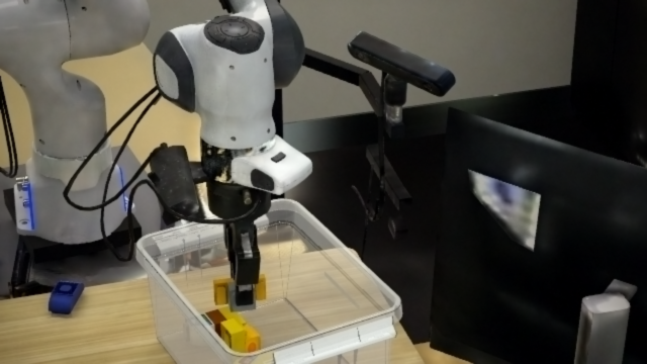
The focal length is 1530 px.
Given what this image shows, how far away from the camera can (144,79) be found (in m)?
3.01

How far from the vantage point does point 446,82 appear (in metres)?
2.07

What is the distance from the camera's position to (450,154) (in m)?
1.89

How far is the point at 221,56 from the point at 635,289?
551 mm

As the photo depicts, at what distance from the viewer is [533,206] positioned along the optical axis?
182.1 centimetres

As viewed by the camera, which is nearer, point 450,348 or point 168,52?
point 168,52

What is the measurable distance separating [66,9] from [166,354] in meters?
0.52

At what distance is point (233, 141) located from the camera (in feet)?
5.69

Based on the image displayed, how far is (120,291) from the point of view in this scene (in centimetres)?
216.1

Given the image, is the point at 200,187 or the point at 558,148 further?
the point at 200,187

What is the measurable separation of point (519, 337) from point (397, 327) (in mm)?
221

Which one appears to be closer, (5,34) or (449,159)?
(449,159)

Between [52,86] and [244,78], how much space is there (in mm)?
599

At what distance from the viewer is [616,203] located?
1767 millimetres

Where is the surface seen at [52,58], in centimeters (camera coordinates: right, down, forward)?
(-38.9, -17.7, 219.6)

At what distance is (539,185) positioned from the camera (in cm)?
181.4

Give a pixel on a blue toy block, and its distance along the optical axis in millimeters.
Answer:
[60,298], 2108 millimeters

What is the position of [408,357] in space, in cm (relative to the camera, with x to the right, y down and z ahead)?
(11.3, 23.1, 202.0)
